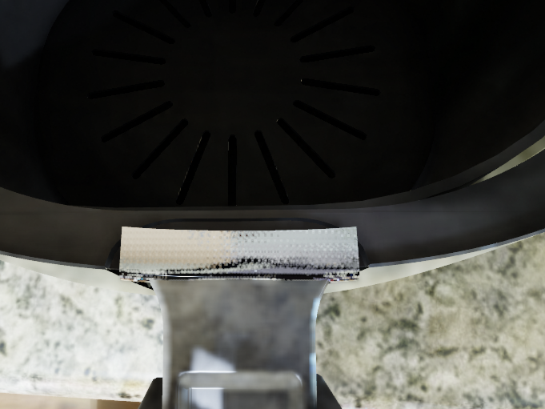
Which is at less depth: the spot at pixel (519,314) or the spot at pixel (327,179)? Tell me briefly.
The spot at pixel (327,179).

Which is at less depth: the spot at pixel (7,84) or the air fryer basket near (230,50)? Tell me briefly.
The spot at pixel (7,84).

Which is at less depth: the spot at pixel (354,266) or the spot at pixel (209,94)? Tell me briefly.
The spot at pixel (354,266).

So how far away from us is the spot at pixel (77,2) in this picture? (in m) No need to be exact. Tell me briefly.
Looks like 0.24 m.

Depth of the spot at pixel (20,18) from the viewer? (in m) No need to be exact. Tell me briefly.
It's about 0.21 m away.

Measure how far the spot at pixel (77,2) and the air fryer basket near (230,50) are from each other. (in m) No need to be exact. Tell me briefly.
Straight line: 0.09 m.

